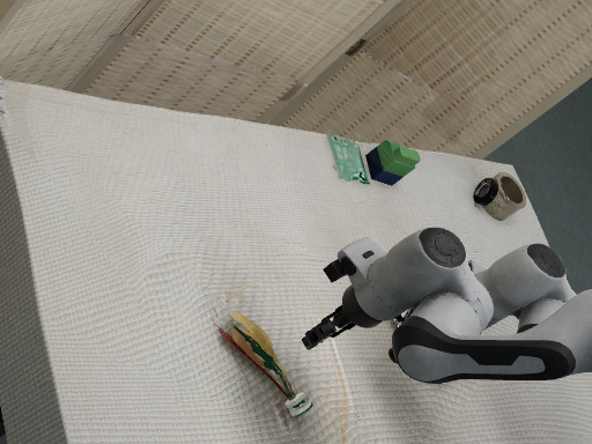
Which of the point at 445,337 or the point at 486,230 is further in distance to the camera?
the point at 486,230

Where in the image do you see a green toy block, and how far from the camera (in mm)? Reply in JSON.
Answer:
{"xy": [400, 157], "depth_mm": 2211}

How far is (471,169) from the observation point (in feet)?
8.362

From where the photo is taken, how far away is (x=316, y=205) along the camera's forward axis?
2092mm

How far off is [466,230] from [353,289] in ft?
2.790

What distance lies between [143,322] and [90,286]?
0.103 metres

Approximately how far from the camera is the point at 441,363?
1.433 m

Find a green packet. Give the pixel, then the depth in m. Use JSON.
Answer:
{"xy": [350, 161], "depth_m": 2.234}

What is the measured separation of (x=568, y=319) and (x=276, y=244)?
71.3cm

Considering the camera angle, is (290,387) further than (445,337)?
Yes

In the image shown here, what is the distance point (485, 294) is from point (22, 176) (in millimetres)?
738

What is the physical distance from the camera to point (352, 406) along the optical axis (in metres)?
1.867

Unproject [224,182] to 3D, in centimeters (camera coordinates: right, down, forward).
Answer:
(-13.2, -7.4, 195.3)

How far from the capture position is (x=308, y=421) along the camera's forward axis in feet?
5.842

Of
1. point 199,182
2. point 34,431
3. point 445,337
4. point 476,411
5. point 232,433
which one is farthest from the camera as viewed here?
point 476,411

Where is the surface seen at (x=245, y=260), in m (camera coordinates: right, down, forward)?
(-0.090, 0.069, 1.882)

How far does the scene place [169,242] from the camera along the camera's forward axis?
178.5 cm

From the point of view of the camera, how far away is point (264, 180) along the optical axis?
6.651 ft

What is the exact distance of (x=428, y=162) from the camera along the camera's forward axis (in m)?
2.440
